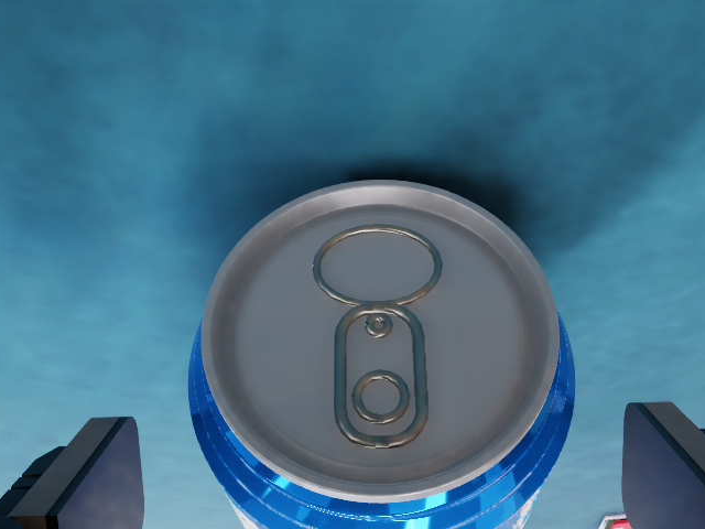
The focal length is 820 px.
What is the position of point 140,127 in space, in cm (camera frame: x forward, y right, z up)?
(13.7, -3.5, 2.3)

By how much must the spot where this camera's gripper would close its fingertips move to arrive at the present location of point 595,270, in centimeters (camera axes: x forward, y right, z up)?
(2.6, 4.7, 3.2)

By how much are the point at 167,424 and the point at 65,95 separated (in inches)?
5.52

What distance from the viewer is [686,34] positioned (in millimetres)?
121

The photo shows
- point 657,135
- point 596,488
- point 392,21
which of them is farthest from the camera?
point 596,488

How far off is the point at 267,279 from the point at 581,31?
0.06m

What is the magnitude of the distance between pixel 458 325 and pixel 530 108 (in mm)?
38

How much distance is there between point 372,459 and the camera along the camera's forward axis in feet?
0.38

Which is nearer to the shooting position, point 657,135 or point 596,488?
point 657,135

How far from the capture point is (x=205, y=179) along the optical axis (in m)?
0.15

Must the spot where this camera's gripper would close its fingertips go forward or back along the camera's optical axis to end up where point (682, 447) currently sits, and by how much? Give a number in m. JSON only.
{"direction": "back", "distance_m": 0.030}

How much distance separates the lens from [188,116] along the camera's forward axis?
0.14 m

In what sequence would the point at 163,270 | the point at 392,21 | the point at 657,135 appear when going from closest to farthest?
the point at 392,21, the point at 657,135, the point at 163,270

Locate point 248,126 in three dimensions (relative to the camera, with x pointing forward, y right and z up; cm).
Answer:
(13.7, -1.7, 2.3)

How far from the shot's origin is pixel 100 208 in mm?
156

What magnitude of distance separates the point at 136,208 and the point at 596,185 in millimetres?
87

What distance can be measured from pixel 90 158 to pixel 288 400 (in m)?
0.06

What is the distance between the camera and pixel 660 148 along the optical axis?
0.14 m

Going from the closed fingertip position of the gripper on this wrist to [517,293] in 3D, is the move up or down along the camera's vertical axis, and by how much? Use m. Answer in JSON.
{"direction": "up", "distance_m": 0.029}

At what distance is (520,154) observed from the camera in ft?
0.47

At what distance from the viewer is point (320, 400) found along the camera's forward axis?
4.79 inches

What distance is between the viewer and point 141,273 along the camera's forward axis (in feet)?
0.58

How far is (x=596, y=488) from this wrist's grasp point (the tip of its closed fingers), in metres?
0.18

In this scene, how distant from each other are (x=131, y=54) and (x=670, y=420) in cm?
10.1

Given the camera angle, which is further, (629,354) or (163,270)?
(629,354)

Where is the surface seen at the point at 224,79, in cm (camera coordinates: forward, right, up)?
(12.8, -2.0, 2.9)
